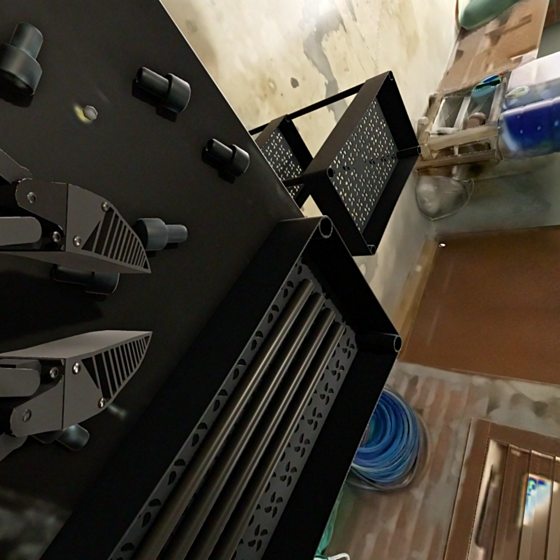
distance camera the small black stepped cylinder at (179, 95)
[centimetres] Return JSON.
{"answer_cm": 24.0}
For this image, determine the depth of the black tiered tray rack at (396, 117). [centimetres] Return JSON.
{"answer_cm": 77.4}
Depth estimate for the blue hose coil at (389, 417), please. [centimetres] Return JSON.
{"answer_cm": 164.1}
hey which is further back, the dark grey stepped cylinder at (19, 80) or the dark grey pole at (239, 474)
Return JSON.
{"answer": "dark grey pole"}
